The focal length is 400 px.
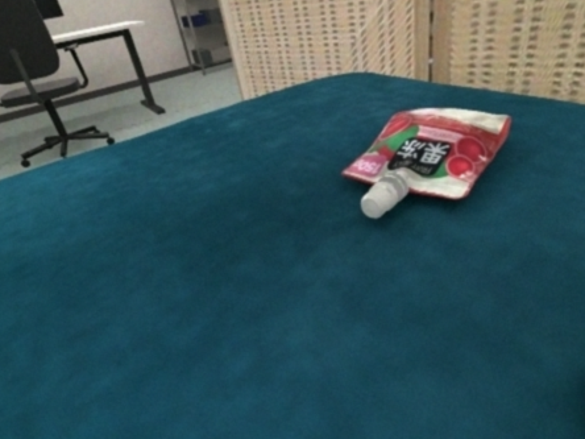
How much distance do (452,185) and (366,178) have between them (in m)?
0.05

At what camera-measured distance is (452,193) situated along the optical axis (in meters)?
0.22

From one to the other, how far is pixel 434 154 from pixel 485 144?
0.04 m

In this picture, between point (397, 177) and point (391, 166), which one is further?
point (391, 166)

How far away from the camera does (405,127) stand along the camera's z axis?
0.28 meters

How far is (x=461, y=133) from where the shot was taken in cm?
25.4

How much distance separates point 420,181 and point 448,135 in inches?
1.78

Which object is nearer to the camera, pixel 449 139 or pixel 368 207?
pixel 368 207

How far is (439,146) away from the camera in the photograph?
0.824 feet

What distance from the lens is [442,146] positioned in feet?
0.82

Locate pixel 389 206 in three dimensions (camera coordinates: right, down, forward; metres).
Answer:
(0.056, -0.008, 0.220)

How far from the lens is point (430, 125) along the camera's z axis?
270 mm

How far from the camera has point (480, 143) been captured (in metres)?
0.25

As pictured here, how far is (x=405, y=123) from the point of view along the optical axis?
281mm

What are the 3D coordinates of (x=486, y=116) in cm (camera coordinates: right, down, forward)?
(13.5, -7.1, 26.7)

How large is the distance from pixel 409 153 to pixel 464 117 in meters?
0.05

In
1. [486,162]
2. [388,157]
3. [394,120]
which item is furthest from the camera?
[394,120]

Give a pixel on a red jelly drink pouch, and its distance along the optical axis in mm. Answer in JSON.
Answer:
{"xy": [447, 150], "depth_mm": 247}
